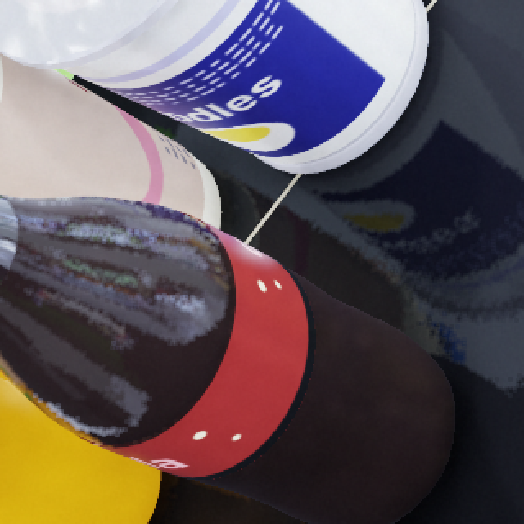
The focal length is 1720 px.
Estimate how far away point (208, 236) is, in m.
0.383
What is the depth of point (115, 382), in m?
0.362
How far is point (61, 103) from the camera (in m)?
0.473
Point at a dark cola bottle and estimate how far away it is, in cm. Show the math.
Location: (154, 369)
Opposite edges: (138, 461), (222, 232)
Size in pixels = √((222 - 138)² + (461 - 232)²) = 244 px
True size ≈ 5.5 cm
Distance = focal length × true size / size in pixels = 1720 × 5.5 / 244 = 38.8 cm
